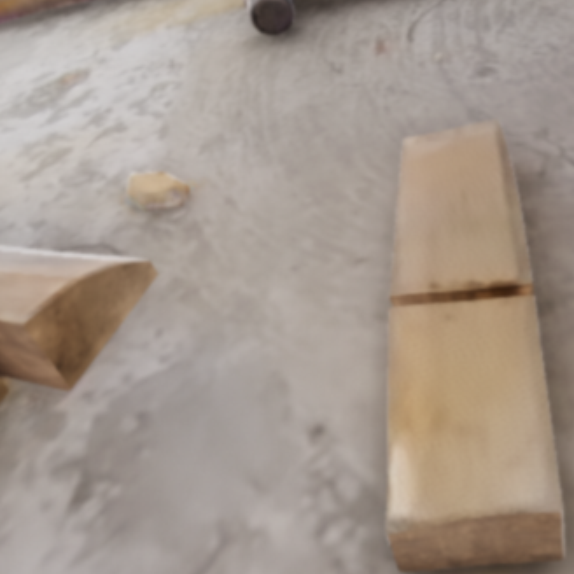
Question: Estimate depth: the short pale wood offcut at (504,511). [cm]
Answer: roughly 14.2 centimetres

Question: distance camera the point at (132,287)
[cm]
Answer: roughly 25.1 centimetres

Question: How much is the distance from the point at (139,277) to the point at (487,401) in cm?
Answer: roughly 13.8 centimetres

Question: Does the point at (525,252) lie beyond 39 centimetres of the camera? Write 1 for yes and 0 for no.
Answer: 0

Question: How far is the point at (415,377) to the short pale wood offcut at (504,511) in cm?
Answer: roughly 4.3 centimetres

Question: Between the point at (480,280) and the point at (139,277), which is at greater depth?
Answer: the point at (139,277)

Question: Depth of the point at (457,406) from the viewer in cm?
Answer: roughly 16.5 centimetres

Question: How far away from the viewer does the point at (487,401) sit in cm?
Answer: roughly 16.3 centimetres

